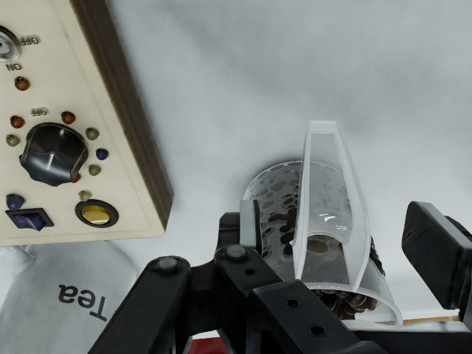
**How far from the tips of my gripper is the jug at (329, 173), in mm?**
23 mm.

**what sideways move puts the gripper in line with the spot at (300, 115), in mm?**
3 mm to the left.

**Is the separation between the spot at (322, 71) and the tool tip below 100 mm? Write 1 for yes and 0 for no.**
1

